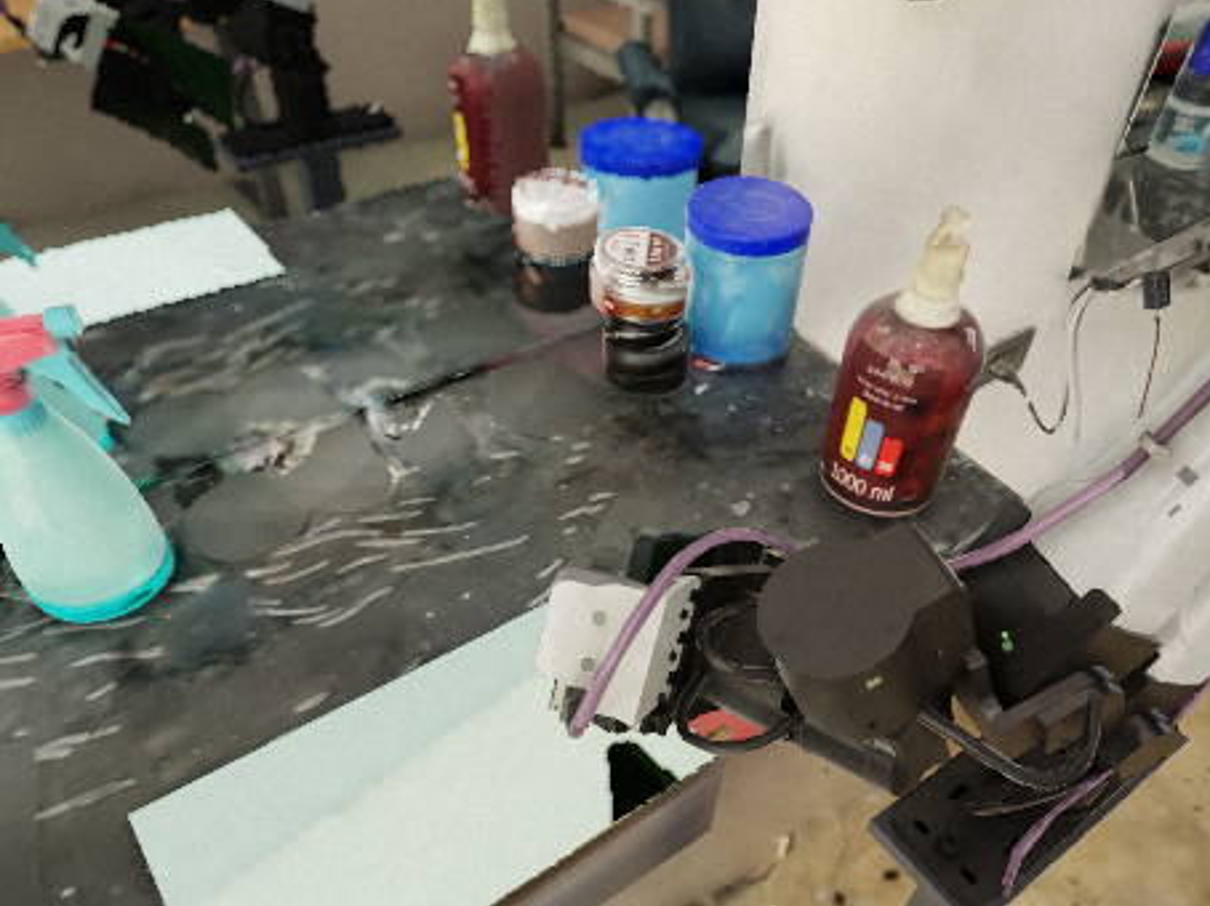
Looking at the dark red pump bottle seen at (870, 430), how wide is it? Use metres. 0.095
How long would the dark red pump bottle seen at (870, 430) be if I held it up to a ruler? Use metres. 0.231
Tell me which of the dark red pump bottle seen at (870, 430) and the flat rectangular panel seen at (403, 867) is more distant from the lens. dark red pump bottle
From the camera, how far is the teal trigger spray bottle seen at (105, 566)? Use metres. 0.577
